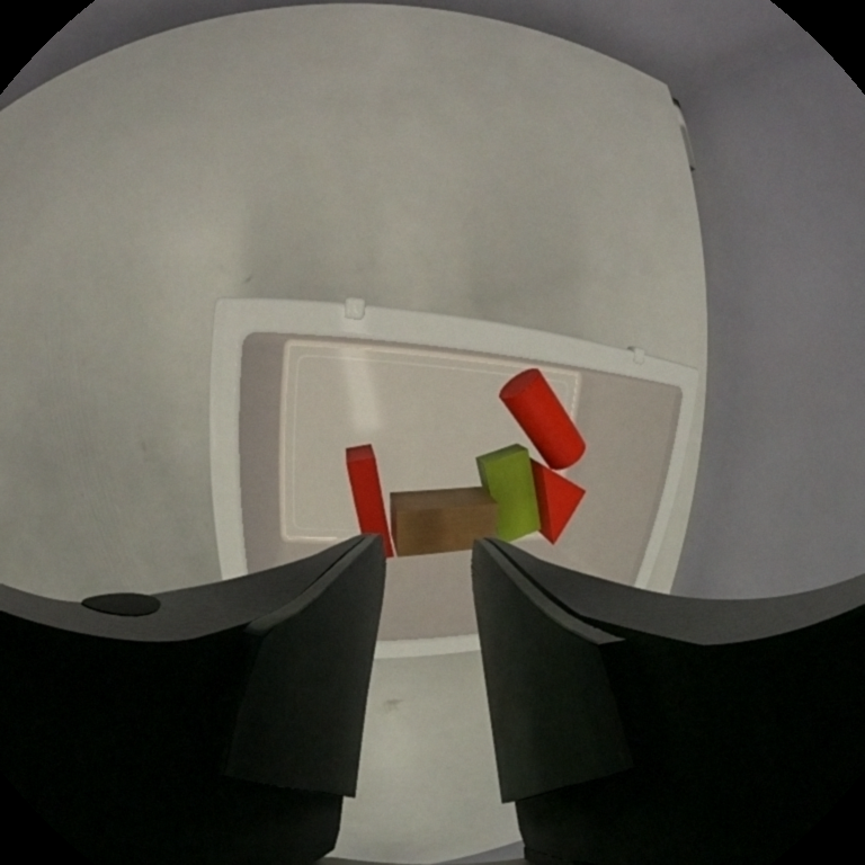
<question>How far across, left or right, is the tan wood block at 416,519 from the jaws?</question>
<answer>0.007 m left</answer>
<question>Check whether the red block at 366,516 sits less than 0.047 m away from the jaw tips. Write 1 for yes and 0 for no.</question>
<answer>0</answer>
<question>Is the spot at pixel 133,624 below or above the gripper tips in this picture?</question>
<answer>Below</answer>
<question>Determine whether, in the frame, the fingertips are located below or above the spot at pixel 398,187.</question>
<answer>Below</answer>
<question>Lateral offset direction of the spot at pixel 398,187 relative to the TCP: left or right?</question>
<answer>Left</answer>
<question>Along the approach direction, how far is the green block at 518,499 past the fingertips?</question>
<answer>0.078 m</answer>
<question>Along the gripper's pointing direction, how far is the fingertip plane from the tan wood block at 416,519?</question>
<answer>0.055 m</answer>
